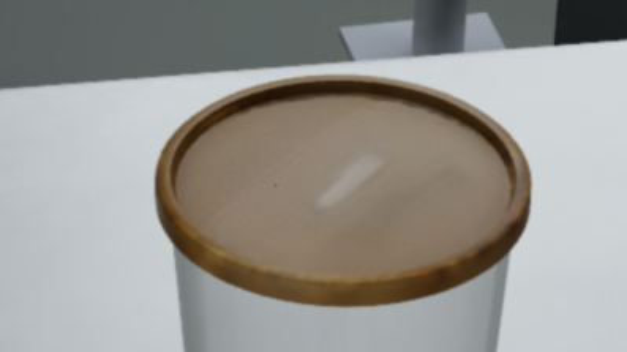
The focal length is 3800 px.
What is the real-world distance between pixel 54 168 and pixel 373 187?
0.861ft

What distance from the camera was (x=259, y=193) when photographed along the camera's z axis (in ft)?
3.260

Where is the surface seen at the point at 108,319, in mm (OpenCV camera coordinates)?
(-63, 44, 1171)

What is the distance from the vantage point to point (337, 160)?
100.7cm

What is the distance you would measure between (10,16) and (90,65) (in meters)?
0.098

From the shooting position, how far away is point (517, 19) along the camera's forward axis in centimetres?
302.0

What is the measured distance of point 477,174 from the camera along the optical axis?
1.002 m

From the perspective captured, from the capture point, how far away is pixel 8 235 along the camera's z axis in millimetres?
1207

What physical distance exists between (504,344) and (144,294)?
11.4cm

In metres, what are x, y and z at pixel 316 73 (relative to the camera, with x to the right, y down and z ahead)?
(0.001, -0.035, 1.288)

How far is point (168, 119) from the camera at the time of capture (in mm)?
1264

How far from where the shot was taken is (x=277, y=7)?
303.2 centimetres

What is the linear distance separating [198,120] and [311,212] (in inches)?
1.93

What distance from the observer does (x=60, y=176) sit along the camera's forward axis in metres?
1.236

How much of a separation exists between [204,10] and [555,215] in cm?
182.0

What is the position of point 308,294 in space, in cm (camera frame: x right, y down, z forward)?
(-0.1, 3.0, 95.8)

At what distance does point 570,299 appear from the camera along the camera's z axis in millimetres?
1182
